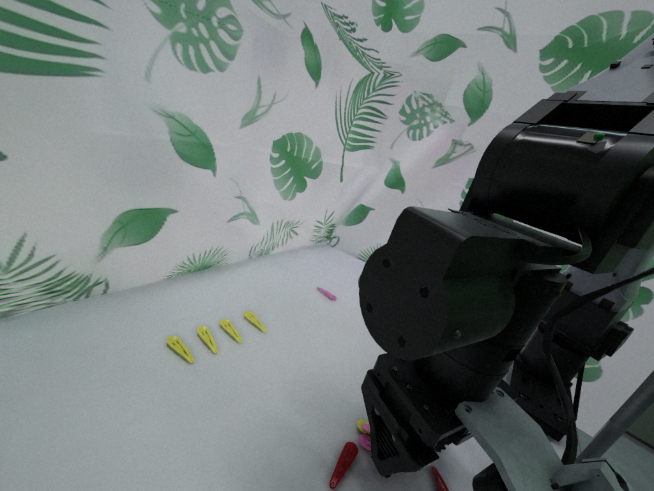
Input: Does the red hair clip located at x=333, y=480 sit beyond the 50 cm mark from the camera?
Output: no
Input: Does pixel x=415, y=236 sit beyond the 20 cm mark from the camera?
Output: no
Input: Does pixel x=372, y=484 sit beyond the 10 cm mark from the camera?
Output: yes
